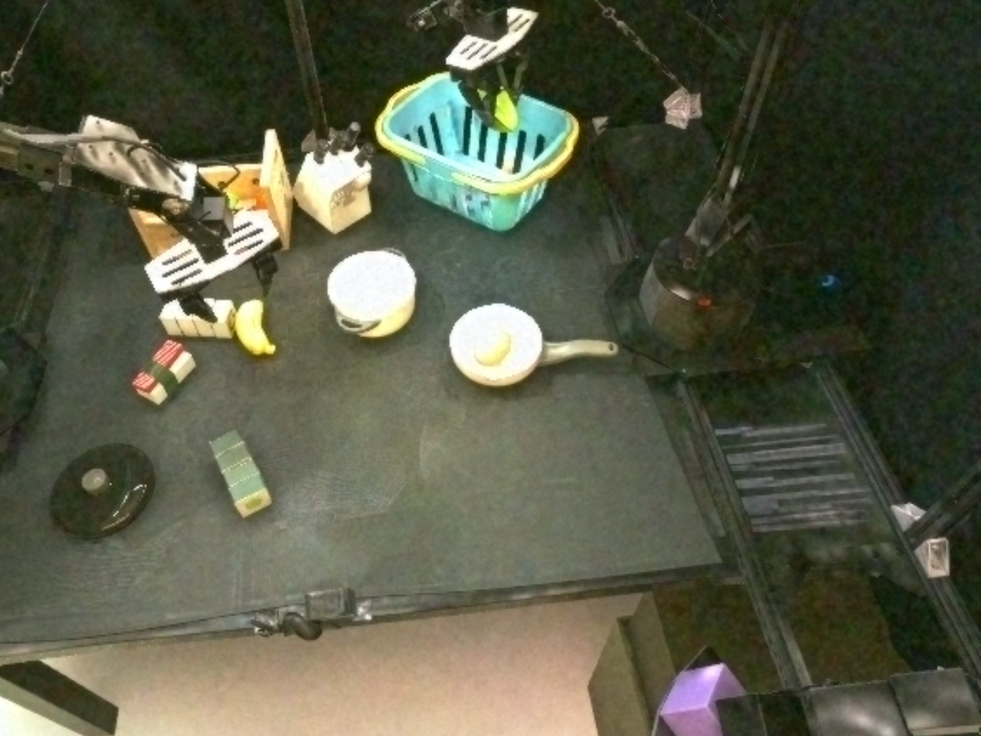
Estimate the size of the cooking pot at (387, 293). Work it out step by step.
Physical size ≈ 11.5 cm
Edges: (332, 306), (416, 280)
Size in pixels = √((416 - 332)² + (306 - 280)²) = 88 px
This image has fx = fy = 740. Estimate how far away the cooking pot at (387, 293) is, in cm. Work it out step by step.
Distance = focal length × physical size / size in pixels = 740 × 11.5 / 88 = 96.7 cm
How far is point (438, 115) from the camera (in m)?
1.143
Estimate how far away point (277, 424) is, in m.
0.899
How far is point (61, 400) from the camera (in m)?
0.944
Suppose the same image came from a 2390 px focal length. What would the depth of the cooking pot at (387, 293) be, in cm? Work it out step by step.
Distance = focal length × physical size / size in pixels = 2390 × 11.5 / 88 = 312.3 cm
